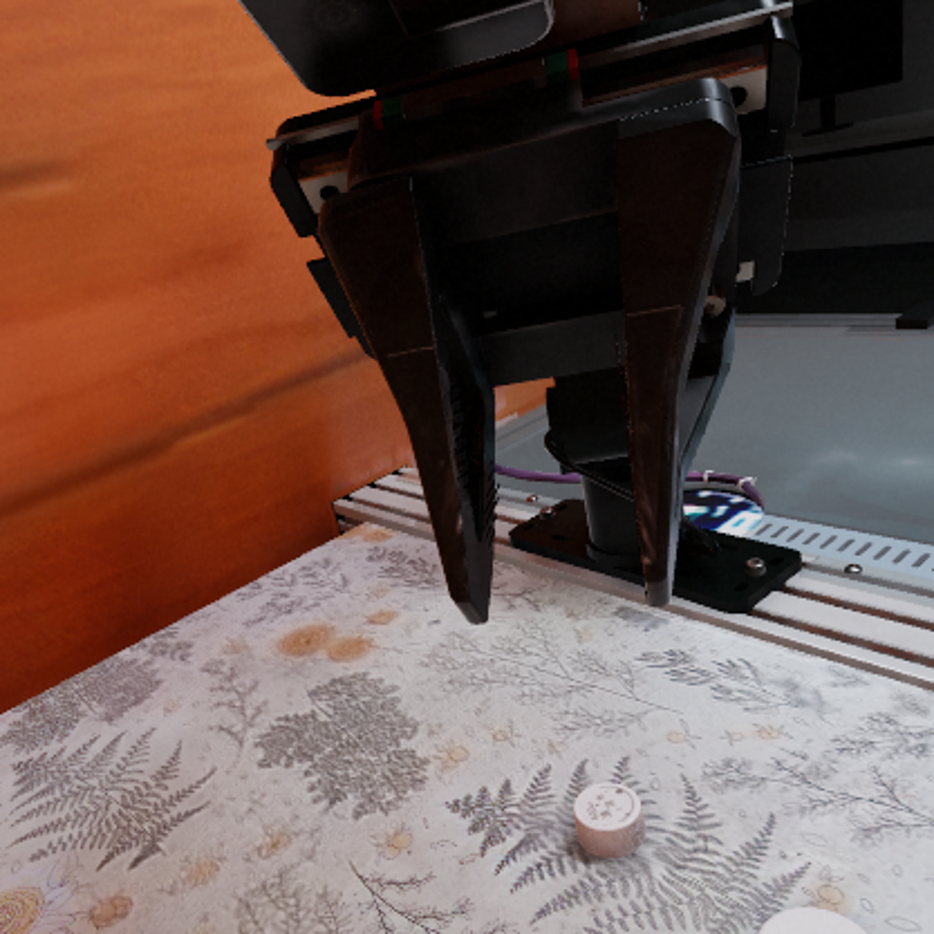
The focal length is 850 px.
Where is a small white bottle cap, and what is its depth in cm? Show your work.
Location: (621, 829)
Edges: (609, 784), (609, 857)
Size in pixels = 857 - 784 = 73 px
Real size ≈ 3.0 cm
Depth = focal length * real size / size in pixels = 850 * 3.0 / 73 = 34.9 cm
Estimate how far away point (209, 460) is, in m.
0.699
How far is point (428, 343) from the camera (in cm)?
15.0
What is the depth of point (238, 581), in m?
0.738
